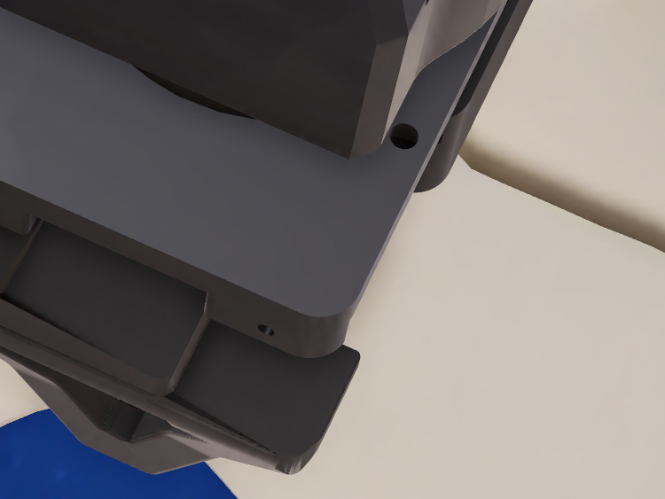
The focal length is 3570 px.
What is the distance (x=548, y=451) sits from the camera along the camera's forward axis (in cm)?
58.0

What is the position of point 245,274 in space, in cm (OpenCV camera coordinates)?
(-1.2, 0.3, 47.6)

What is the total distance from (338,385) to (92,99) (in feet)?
0.178

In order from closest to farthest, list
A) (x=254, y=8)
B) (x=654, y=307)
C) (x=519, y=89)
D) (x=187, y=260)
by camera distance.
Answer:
(x=254, y=8), (x=187, y=260), (x=654, y=307), (x=519, y=89)

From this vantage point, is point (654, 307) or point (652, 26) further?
point (652, 26)

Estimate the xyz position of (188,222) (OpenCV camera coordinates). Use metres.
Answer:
(-0.019, -0.004, 0.479)

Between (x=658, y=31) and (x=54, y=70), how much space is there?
184mm

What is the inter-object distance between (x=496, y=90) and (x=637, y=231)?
0.036 metres

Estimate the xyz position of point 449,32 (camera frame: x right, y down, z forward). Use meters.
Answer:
(0.015, -0.028, 0.466)

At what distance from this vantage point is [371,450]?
57.6 centimetres

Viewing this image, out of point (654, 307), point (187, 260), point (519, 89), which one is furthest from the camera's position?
point (519, 89)

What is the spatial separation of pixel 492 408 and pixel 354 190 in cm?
10.6

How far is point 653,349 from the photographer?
0.591m

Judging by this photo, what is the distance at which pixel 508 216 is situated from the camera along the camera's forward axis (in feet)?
1.964

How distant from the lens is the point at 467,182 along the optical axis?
23.65 inches

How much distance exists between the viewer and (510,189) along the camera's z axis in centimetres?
60.1

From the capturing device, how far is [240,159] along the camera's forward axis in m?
0.484

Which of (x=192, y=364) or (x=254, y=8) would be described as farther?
(x=192, y=364)

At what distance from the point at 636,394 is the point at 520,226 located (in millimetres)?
35

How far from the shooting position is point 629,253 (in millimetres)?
598

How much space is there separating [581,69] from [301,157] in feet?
0.529

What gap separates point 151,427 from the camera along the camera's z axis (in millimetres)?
550

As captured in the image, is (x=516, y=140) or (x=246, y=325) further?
(x=516, y=140)
